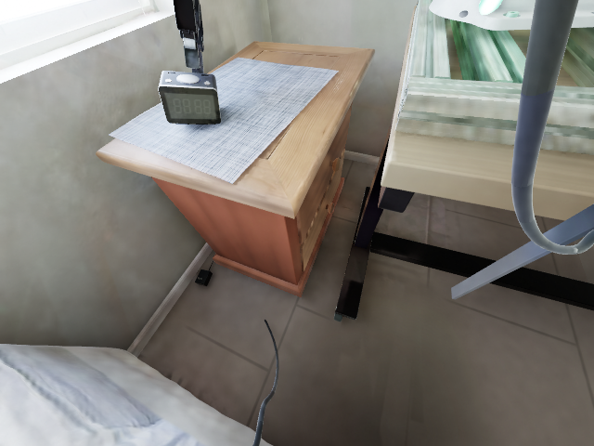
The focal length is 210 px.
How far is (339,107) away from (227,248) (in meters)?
0.53

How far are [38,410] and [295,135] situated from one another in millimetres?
504

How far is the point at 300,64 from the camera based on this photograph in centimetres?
59.1

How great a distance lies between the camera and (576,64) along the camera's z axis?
25.2 centimetres

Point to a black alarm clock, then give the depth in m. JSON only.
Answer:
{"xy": [193, 94], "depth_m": 0.381}

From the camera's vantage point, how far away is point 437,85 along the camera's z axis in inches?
7.67

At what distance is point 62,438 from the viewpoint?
22.1 centimetres

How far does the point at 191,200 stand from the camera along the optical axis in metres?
0.50

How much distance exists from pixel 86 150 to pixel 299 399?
0.87 metres

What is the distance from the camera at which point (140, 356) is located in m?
0.74

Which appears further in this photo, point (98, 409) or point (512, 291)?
point (512, 291)

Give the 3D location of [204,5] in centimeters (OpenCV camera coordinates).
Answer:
(-27.1, -63.9, 61.0)

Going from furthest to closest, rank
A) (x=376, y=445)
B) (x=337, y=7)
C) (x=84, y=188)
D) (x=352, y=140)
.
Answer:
(x=352, y=140) > (x=337, y=7) > (x=376, y=445) > (x=84, y=188)

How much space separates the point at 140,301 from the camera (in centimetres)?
70.0

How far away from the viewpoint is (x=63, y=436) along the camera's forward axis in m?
0.22

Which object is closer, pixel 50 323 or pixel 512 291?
pixel 50 323

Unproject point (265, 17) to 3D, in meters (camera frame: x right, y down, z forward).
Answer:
(-0.130, -0.858, 0.867)

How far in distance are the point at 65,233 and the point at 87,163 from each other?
166 mm

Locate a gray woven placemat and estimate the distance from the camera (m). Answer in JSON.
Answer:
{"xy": [270, 90], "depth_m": 0.504}
